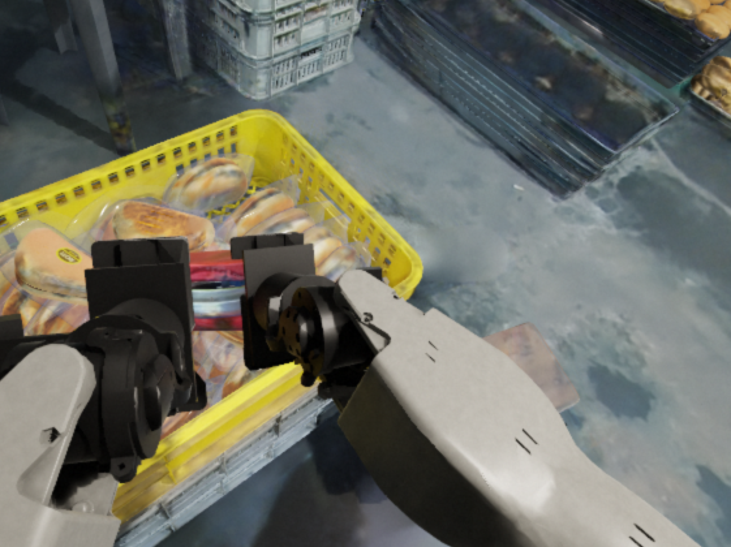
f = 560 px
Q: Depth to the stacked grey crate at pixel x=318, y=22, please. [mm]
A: ~1498 mm
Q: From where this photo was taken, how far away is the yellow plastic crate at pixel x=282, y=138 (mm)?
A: ~935 mm
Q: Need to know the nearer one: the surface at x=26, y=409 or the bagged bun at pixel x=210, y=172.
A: the surface at x=26, y=409
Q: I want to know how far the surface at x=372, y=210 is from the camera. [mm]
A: ~848 mm
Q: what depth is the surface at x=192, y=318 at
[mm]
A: ~415 mm
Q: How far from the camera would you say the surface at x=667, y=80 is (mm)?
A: ~1920 mm
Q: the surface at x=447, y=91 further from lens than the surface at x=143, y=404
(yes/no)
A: yes
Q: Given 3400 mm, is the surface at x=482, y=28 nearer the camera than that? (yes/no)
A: yes
